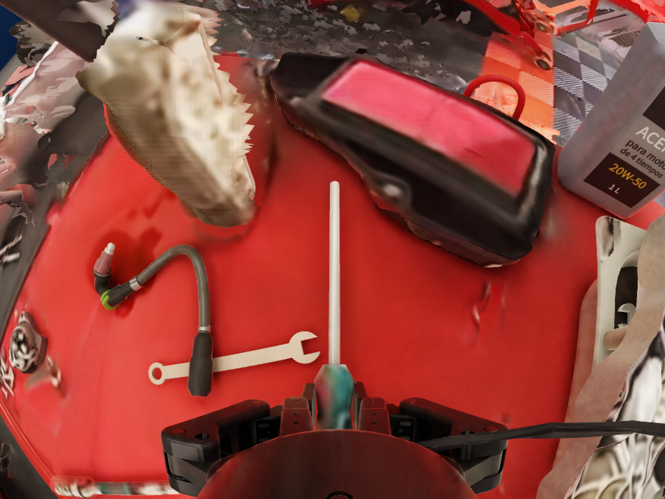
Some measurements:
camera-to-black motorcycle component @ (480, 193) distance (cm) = 21.8
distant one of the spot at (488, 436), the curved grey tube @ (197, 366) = curved grey tube @ (197, 366)
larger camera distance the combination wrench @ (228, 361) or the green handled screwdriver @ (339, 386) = combination wrench
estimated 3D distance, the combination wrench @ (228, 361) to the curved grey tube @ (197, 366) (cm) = 2.6
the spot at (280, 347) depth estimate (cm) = 22.8
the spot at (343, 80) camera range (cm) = 25.5
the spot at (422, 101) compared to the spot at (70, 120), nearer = spot at (422, 101)
